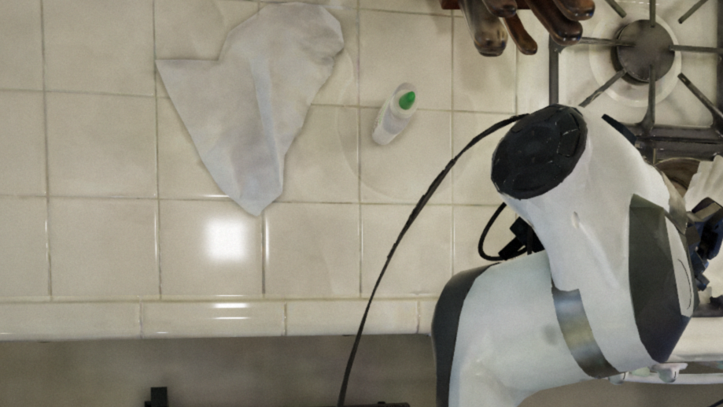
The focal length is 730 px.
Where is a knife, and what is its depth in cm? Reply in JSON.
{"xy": [501, 1], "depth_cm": 59.5}
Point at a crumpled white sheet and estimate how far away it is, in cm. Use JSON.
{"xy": [247, 130], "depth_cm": 81.1}
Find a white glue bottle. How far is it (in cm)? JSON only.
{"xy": [384, 131], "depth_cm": 77.4}
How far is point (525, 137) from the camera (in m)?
0.468
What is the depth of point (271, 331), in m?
0.834
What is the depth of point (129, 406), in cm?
166.5
